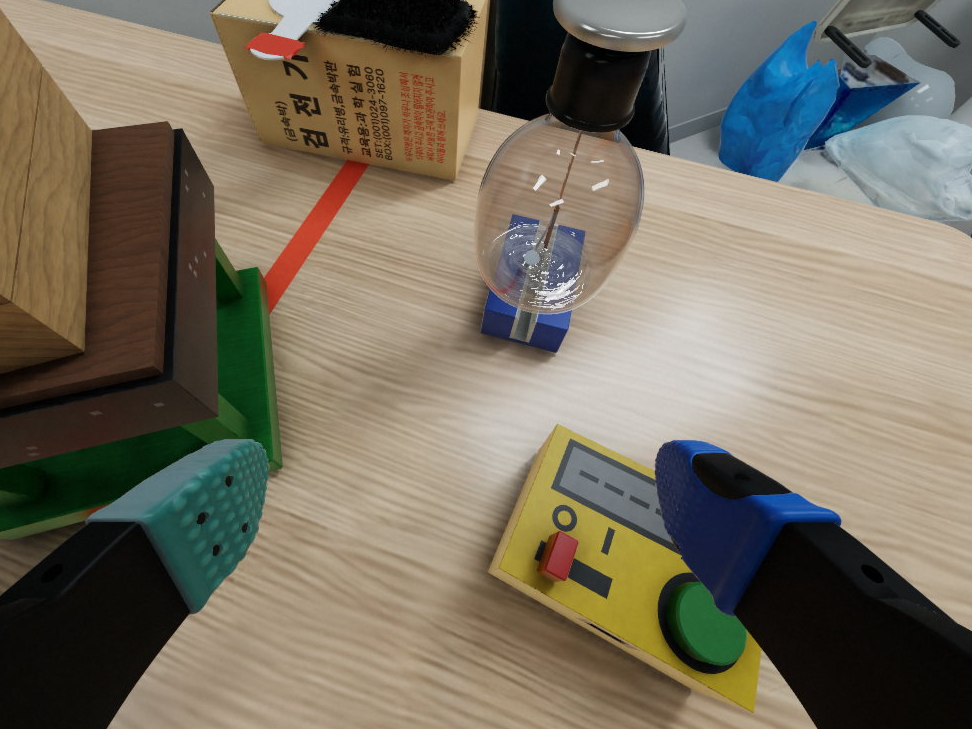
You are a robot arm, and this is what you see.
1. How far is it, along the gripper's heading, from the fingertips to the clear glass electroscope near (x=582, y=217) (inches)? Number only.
4.7
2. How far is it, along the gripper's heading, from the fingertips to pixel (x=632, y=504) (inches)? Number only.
2.0
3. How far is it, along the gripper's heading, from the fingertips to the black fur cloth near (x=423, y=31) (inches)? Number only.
9.7
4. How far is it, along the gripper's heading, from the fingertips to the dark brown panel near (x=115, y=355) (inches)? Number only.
1.4
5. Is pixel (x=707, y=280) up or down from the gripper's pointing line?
down
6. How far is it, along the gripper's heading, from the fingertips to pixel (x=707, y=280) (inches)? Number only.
8.7
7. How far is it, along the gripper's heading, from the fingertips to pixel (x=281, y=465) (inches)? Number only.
3.5
